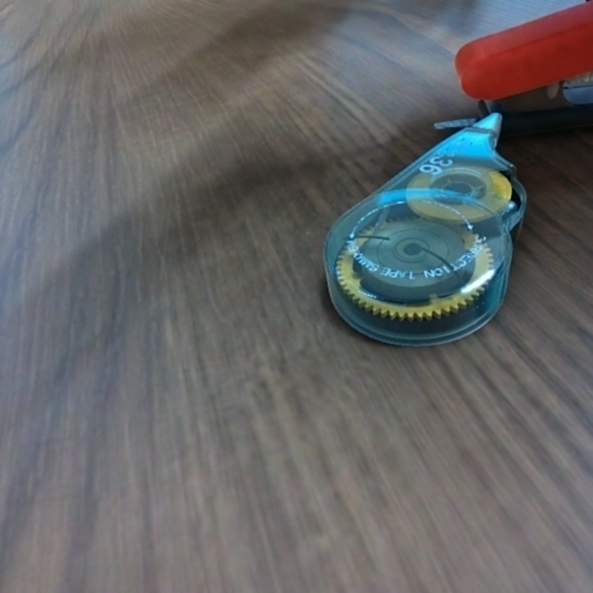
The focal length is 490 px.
| the point at column 362, row 530 depth estimate | 9.3 cm |
| estimated 3D distance, the point at column 305, row 65 to the point at column 23, row 415 | 22.8 cm |
| the point at column 23, row 415 z distance from camera | 12.8 cm |
| lens-to-point at column 269, row 553 distance | 9.3 cm |
| farther object (the point at column 492, row 486 | the point at column 65, row 180) | The point at column 65, row 180 |
| d(the point at column 362, row 530, the point at column 492, row 486) | 2.6 cm |
